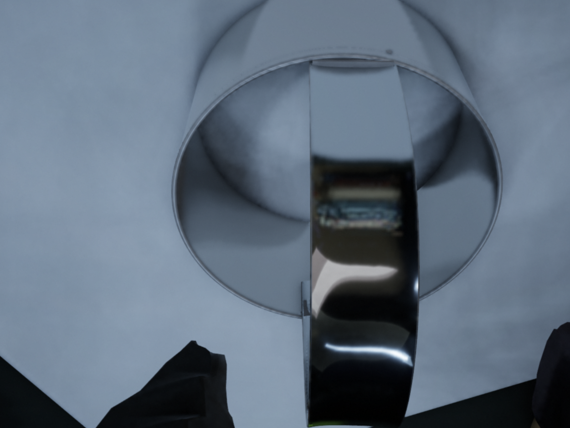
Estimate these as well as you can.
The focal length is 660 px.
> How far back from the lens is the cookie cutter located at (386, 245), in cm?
8.8 cm
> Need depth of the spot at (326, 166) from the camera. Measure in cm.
9.1 cm
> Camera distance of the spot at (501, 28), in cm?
14.2 cm
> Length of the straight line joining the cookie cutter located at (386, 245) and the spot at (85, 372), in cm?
15.7 cm
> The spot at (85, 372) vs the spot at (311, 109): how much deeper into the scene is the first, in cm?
11.7 cm
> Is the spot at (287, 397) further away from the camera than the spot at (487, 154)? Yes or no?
yes
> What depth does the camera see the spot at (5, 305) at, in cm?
19.6 cm
